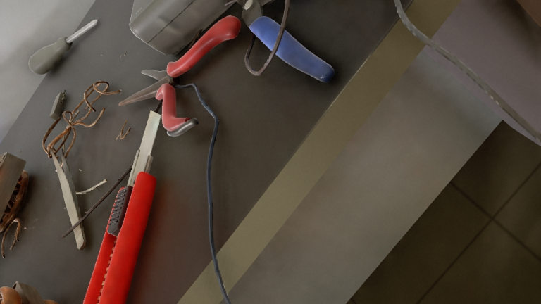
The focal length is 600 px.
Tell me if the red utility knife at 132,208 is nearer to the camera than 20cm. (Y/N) N.
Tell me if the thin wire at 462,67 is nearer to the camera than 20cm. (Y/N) N.
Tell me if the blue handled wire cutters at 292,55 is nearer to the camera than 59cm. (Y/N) Y.
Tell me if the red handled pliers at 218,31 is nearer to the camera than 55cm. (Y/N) Y.
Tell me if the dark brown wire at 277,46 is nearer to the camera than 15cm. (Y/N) N.
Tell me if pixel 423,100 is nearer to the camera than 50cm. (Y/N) N.
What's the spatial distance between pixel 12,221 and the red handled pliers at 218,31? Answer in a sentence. That's roughly 32.7cm.
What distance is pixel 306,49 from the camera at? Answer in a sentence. I'd say 31.6cm.
